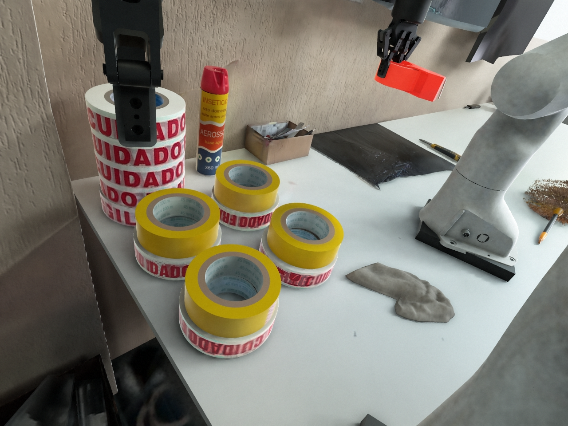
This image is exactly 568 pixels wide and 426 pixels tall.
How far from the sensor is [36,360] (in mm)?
719

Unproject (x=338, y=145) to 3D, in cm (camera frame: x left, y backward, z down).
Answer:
(-17.9, -105.7, -22.2)

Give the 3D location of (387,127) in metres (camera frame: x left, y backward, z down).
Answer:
(-0.427, -1.326, -0.356)

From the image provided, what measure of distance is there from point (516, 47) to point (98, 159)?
6.241 feet

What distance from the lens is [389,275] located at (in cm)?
59.7

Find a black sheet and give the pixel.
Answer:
[393, 153]

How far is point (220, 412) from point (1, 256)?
0.463 meters

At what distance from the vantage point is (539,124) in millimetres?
599

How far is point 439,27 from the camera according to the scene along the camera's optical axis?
4.044 feet

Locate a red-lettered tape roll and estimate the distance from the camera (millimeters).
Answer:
[168,151], 522 millimeters

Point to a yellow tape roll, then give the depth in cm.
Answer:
(244,313), 39.1 cm

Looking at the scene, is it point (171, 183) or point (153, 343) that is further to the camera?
point (153, 343)

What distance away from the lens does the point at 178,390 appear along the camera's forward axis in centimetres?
106.6

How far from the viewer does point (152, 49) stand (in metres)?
0.153

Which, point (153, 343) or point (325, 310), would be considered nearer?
point (325, 310)

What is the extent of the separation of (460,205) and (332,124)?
0.585 meters

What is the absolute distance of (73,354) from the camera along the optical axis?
0.787 metres

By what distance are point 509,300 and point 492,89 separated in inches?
15.92

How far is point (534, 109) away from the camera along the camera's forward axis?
19.75 inches
